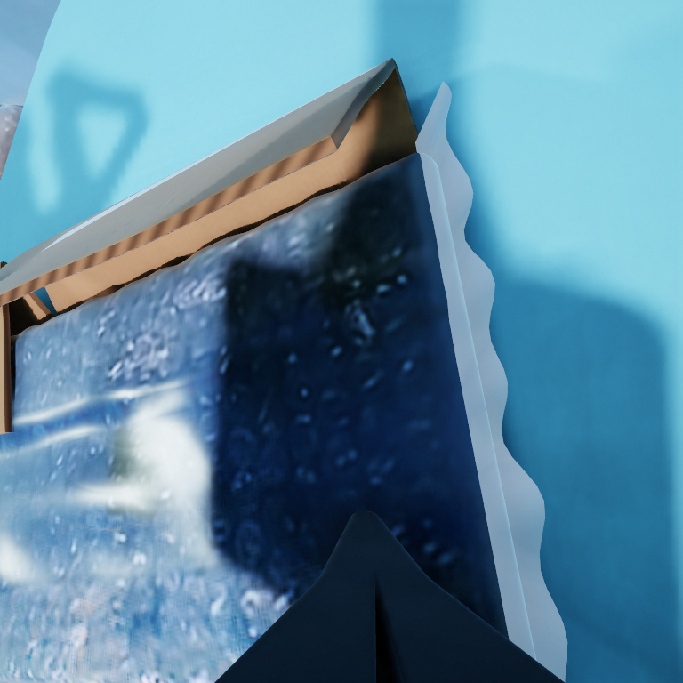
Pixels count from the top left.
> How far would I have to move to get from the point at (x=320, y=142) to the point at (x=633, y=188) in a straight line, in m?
0.07 m.
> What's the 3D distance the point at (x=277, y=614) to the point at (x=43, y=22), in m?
0.51 m.
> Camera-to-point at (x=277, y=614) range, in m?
0.13 m.
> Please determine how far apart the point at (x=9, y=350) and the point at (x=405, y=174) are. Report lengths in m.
0.16 m.
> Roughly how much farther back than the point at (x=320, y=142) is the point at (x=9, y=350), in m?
0.12 m.
